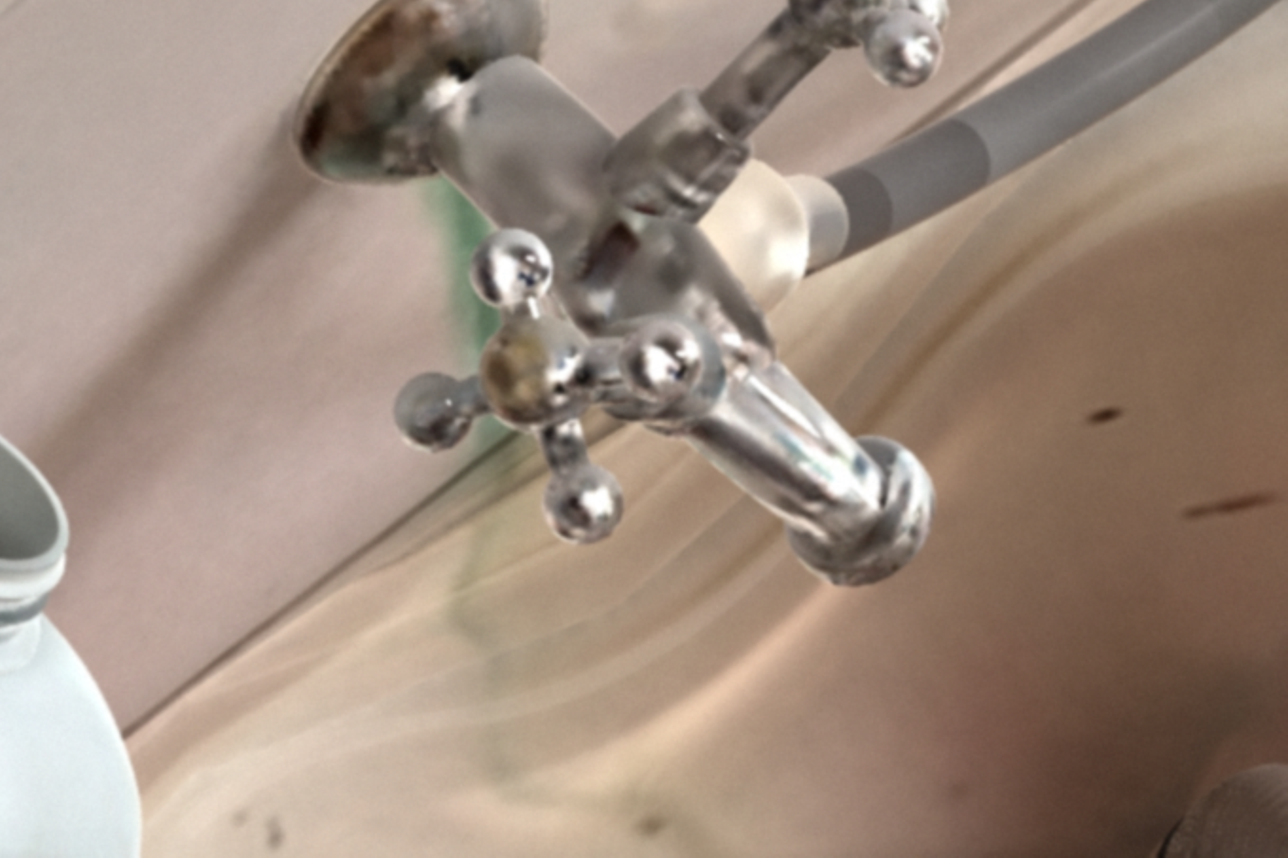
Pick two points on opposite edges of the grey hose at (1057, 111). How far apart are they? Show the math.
Physical span ~ 1.6 cm
Edge pixels: (1032, 68), (1073, 137)
Span in pixels = sqrt((1073 - 1032)**2 + (137 - 68)**2) = 80 px
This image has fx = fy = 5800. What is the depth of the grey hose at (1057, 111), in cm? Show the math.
Depth = focal length * physical span / span in pixels = 5800 * 1.6 / 80 = 116.0 cm
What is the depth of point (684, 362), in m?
0.921
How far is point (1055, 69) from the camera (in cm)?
113.6
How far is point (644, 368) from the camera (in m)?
0.921
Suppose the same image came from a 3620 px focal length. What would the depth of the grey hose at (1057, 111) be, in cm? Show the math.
Depth = focal length * physical span / span in pixels = 3620 * 1.6 / 80 = 72.4 cm
